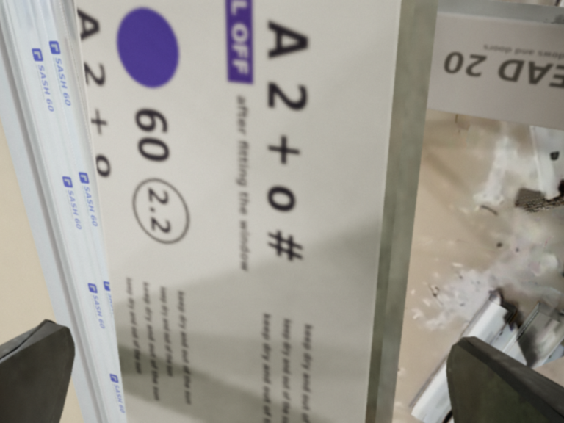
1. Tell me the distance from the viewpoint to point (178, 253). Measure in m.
Close to 0.120 meters.
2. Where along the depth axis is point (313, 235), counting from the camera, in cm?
It's 10.7 centimeters away.
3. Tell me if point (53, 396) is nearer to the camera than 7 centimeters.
Nope
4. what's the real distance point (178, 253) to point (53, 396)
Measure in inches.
Straight line: 1.8 inches.
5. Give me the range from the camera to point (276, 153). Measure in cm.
Its depth is about 10.3 centimeters.
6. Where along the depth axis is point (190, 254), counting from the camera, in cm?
Roughly 11.9 centimeters from the viewpoint.
